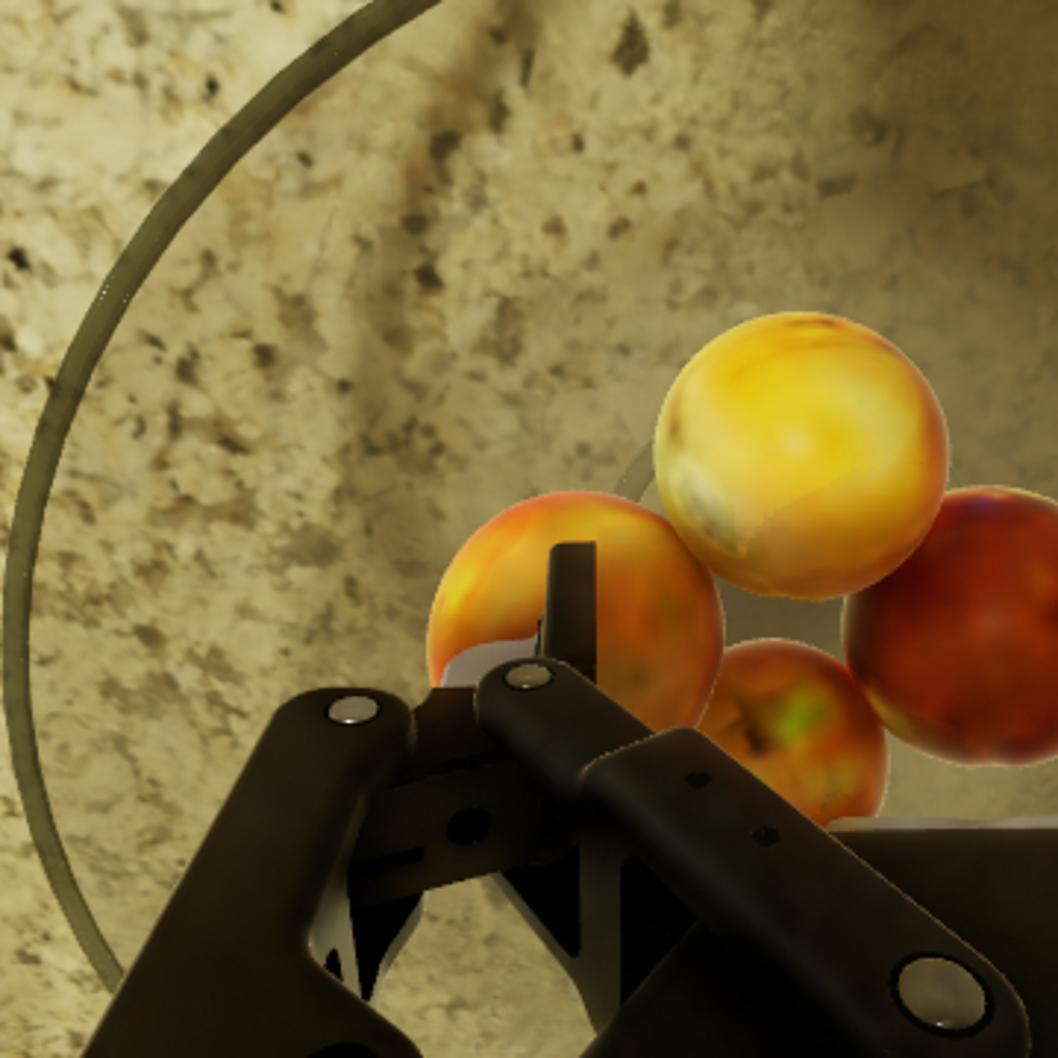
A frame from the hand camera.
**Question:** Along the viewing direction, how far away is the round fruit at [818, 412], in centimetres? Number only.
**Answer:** 18.7

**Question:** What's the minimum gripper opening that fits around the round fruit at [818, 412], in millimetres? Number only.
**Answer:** 57

